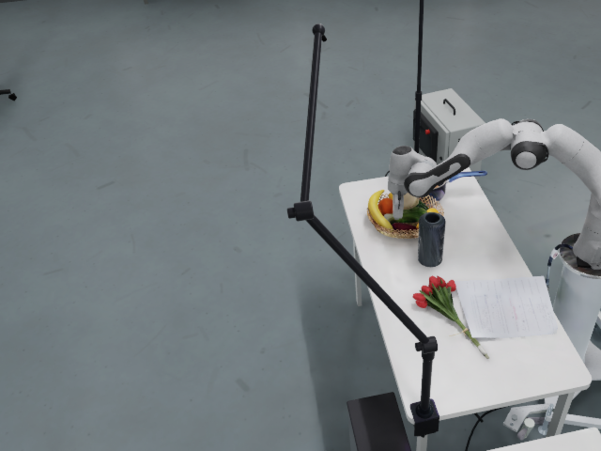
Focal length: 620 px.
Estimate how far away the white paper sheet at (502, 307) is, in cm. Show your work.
Physical size ≈ 31.5 cm
Opposite edges: (463, 310), (552, 305)
Apparent size = √((552 − 463)² + (310 − 305)²) = 89 px
Distance = focal length × physical size / apparent size = 620 × 31.5 / 89 = 219.4 cm
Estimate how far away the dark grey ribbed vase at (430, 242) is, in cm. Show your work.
Physical size ≈ 20.7 cm
Opposite edges: (430, 266), (432, 212)
Apparent size = √((432 − 430)² + (266 − 212)²) = 54 px
Distance = focal length × physical size / apparent size = 620 × 20.7 / 54 = 237.7 cm
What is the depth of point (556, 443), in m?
1.771
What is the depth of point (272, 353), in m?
2.966
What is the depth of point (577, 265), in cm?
229.9
